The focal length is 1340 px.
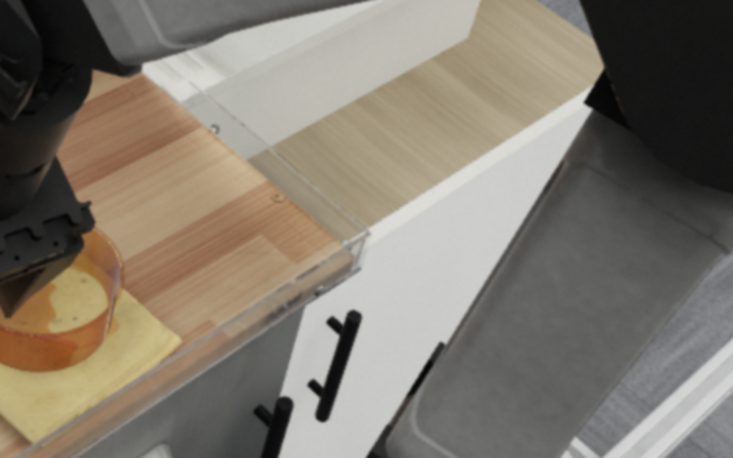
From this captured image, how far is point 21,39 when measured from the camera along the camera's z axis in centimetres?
46.3

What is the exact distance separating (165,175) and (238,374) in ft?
0.443

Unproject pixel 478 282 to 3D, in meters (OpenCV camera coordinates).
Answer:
(0.102, 0.049, 1.252)

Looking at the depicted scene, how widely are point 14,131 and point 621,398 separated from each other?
46.13 inches

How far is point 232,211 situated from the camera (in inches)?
32.33

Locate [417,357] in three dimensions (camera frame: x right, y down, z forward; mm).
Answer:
(46, 118, 1258)

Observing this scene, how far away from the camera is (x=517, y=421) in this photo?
1.593ft

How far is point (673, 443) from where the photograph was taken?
2.530ft

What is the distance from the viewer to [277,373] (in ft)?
2.958

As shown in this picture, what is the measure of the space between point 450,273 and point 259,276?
16.02 inches

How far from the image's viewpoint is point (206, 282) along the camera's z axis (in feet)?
2.551

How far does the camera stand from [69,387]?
697mm

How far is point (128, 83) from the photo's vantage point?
34.64 inches

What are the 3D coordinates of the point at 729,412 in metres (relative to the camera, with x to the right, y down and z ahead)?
(0.414, 0.208, 1.605)

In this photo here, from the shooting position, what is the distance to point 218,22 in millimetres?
435
